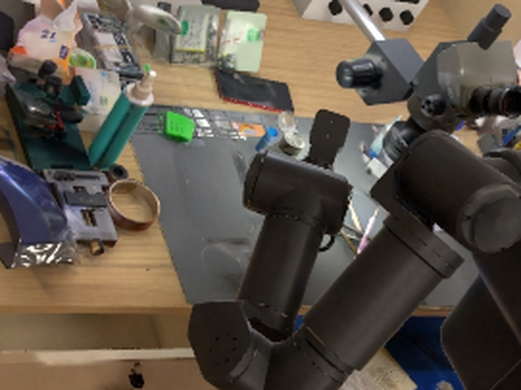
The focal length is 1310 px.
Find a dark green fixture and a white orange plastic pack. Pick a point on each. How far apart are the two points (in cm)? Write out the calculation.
Dark green fixture: pixel (45, 145), depth ≈ 191.7 cm
White orange plastic pack: pixel (64, 20), depth ≈ 201.1 cm
Offset across the image ≈ 19.1 cm
Depth offset = 201.1 - 191.7 = 9.4 cm
Distance = √(offset across the image² + depth offset²) = √(19.1² + 9.4²) = 21.3 cm
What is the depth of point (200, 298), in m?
1.84
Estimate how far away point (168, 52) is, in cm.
219.3
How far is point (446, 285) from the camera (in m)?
2.07
